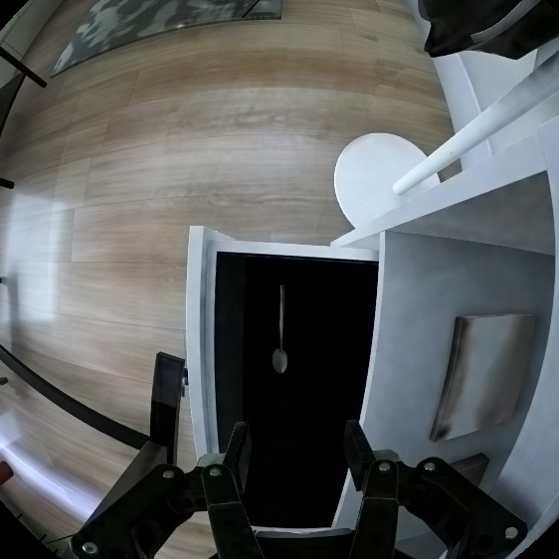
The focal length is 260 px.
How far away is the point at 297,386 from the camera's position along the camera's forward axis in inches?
18.68

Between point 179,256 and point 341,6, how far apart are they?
114.8 centimetres

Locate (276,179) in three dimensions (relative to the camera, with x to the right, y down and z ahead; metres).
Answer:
(-0.010, -0.254, 0.616)

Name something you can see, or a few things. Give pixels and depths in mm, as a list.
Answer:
- booklet (462, 409): 220 mm
- teaspoon (279, 365): 463 mm

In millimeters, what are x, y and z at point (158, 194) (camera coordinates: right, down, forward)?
(-335, -230, 622)

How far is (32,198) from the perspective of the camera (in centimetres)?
63.0

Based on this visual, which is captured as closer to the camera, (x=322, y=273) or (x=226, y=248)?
(x=226, y=248)

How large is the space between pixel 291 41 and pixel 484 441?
113.2 cm

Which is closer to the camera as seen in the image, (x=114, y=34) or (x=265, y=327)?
(x=265, y=327)

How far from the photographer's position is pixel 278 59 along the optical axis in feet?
1.955

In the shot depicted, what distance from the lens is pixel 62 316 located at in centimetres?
64.6

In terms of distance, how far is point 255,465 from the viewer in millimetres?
465

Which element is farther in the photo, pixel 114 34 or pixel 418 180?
pixel 114 34

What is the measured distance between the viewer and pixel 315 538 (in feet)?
0.162

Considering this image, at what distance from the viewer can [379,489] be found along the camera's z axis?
6.5 centimetres

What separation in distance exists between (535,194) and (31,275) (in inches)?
47.39

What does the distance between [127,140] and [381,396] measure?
88.7 centimetres

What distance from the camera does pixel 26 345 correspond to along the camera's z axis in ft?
2.157
